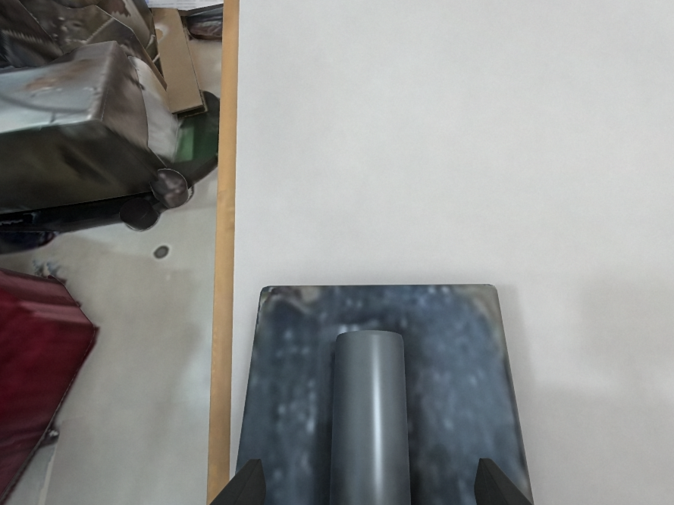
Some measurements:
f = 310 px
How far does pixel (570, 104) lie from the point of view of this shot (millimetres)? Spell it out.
Two hundred twenty-nine millimetres
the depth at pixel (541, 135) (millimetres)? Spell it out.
Two hundred seventeen millimetres
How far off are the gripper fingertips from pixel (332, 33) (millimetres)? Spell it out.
Three hundred twelve millimetres
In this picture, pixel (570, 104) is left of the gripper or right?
Right
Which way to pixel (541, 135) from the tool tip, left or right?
Right
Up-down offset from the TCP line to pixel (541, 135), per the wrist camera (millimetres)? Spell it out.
Up: ninety millimetres
